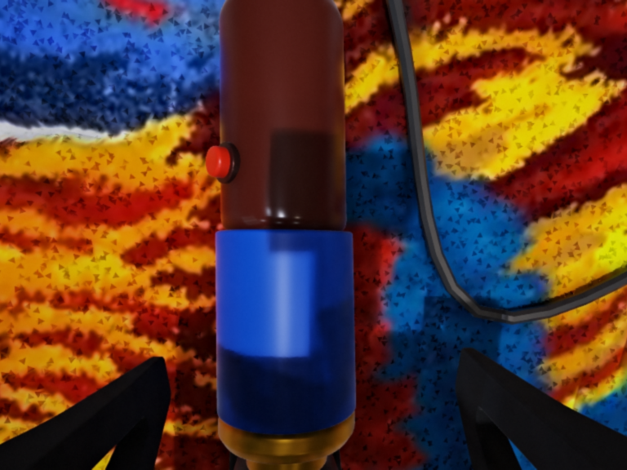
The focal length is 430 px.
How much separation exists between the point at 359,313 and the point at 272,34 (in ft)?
0.351

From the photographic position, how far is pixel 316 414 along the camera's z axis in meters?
0.119

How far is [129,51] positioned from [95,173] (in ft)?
0.156

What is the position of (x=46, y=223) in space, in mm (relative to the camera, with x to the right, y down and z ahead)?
(-99, -4, 165)

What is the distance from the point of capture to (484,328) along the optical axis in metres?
0.176

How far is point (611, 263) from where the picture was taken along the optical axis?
0.576ft

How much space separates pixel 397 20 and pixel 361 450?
16.8 centimetres

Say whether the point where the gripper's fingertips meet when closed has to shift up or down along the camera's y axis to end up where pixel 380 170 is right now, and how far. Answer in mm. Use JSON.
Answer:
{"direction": "up", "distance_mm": 61}

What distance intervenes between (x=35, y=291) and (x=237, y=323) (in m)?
0.090

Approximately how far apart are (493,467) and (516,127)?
0.129 meters

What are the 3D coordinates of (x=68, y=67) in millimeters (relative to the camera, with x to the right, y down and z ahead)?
(-91, -63, 166)

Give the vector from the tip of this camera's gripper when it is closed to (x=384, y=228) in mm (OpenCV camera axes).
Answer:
(29, -38, 61)

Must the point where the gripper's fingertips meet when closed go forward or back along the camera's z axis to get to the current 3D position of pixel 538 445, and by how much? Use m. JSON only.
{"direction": "back", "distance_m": 0.042}

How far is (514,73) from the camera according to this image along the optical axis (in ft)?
0.553

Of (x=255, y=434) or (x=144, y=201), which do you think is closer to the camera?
(x=255, y=434)

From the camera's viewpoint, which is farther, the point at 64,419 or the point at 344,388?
the point at 344,388

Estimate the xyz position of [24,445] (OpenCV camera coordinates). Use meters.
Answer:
(-0.045, 0.033, 0.070)

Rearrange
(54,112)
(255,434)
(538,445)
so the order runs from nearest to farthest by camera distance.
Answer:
(538,445)
(255,434)
(54,112)

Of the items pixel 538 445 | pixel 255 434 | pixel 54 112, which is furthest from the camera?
pixel 54 112

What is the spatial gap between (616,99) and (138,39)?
18.9cm

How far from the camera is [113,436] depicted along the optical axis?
8.6cm

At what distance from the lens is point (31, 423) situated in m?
0.163

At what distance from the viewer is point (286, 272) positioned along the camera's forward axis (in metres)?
0.119

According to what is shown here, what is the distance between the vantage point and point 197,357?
17.3 cm

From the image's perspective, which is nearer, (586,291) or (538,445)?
(538,445)

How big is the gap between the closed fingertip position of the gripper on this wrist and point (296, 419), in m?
0.016

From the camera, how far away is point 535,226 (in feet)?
0.571
